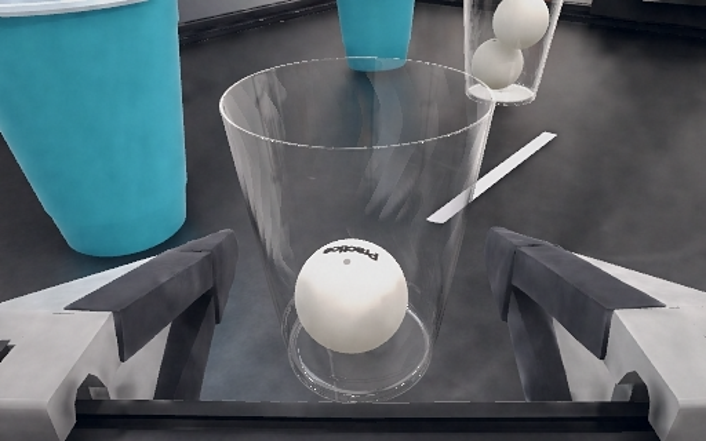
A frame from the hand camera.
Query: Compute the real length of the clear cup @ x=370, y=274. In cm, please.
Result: 10.7
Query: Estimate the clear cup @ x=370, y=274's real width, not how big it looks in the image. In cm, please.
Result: 6.2
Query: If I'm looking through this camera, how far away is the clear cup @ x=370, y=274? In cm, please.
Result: 14.0
